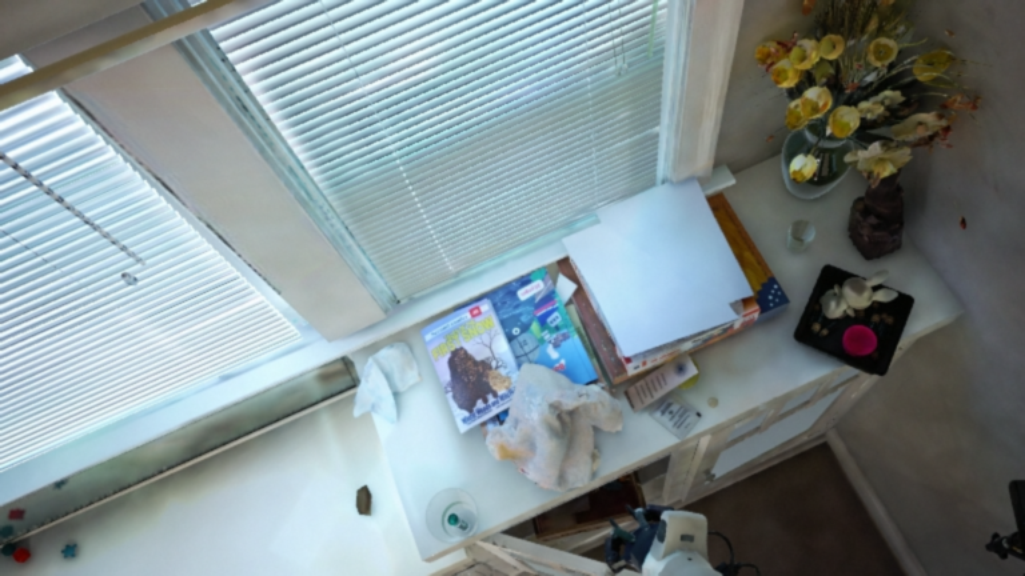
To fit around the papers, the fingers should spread 0.27 meters.
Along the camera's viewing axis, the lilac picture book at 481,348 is 1.49 meters out.
